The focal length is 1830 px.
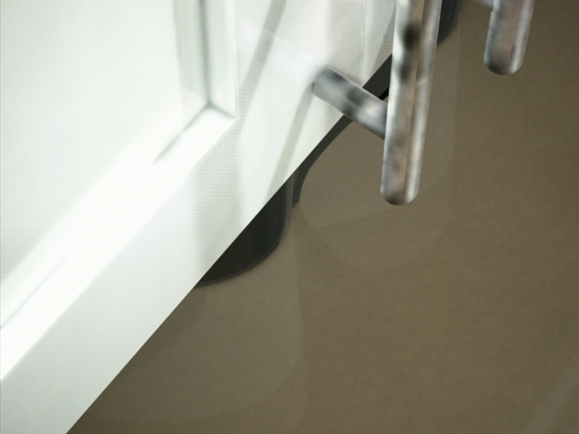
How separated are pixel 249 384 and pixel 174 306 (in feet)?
1.598

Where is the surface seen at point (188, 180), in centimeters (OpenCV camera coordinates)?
(-2.4, -0.9, 44.1)

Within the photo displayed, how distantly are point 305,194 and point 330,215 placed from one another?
2.0cm

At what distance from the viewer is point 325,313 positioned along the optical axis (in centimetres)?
98.5

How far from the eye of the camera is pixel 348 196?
102.2 centimetres

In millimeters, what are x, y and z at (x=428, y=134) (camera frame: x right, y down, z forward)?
(79, -47, 1042)

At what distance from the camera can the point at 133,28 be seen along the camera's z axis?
39.1 centimetres

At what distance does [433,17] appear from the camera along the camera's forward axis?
0.415m

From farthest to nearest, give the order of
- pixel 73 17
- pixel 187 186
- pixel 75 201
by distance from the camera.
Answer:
1. pixel 187 186
2. pixel 75 201
3. pixel 73 17

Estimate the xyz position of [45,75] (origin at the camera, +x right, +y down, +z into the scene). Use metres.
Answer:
(-0.049, -0.029, 0.368)

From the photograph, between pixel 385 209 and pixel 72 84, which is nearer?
pixel 72 84

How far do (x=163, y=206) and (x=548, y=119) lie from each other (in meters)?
0.639

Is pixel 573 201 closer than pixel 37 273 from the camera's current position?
No

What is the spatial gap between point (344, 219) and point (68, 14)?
2.157ft

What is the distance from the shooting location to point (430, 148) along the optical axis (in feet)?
3.405

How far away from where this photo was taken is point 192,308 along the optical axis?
38.84 inches

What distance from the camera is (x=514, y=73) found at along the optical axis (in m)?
1.063

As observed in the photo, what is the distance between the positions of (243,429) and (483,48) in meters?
0.279

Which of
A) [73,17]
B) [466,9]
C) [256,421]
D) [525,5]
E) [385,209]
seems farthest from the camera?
[466,9]

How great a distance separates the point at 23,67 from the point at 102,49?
0.028 metres

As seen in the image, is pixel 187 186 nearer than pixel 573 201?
Yes

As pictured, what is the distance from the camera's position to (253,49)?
1.413ft

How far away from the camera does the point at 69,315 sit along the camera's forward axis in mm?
424
